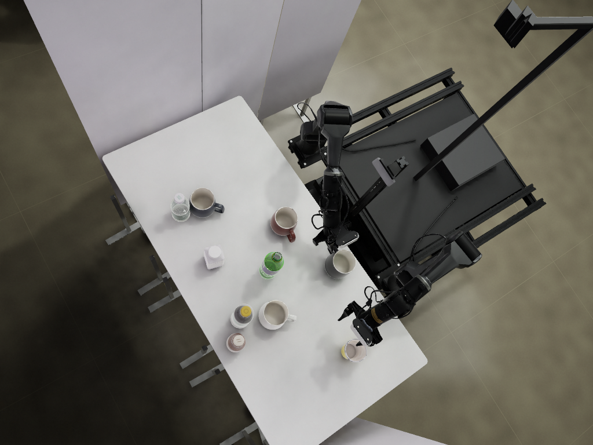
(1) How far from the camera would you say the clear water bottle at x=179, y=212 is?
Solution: ~1.57 meters
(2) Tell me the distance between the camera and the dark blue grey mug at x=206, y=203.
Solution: ~1.71 meters
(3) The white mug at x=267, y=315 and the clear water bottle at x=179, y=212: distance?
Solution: ~0.45 meters
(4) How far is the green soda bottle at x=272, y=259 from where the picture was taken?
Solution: ~1.47 meters
